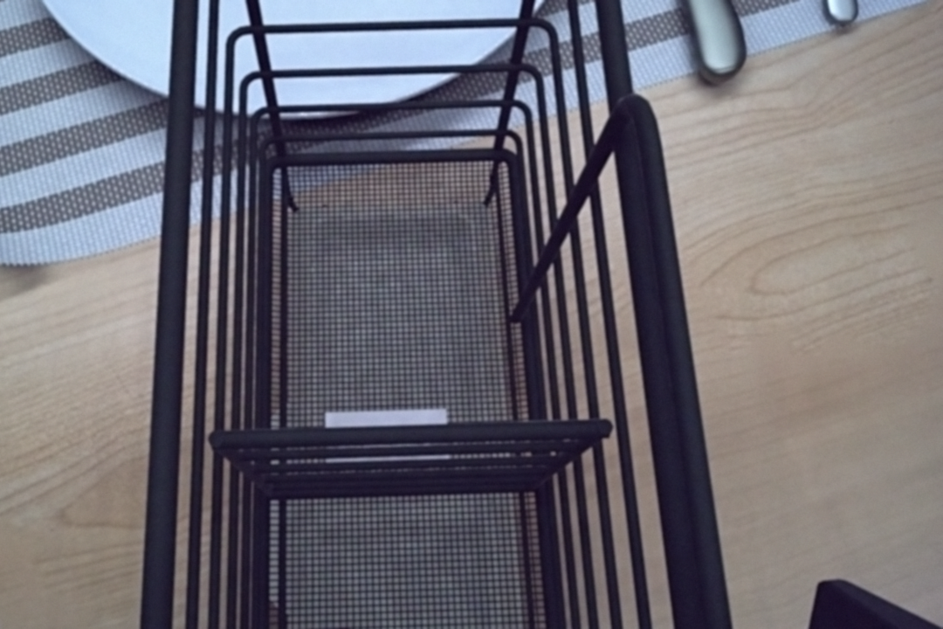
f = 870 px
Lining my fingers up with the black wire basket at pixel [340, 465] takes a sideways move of 0.011 meters left.
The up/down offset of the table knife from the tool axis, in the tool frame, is 0.043 meters up.
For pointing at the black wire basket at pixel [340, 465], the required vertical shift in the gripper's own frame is down.
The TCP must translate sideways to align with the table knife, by 0.115 meters right.
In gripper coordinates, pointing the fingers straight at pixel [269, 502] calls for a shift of 0.031 meters left and 0.058 meters down.
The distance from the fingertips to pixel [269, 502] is 0.126 meters.
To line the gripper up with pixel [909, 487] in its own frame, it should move 0.157 meters right and 0.073 meters down.
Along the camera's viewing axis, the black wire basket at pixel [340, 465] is 0.187 meters out.
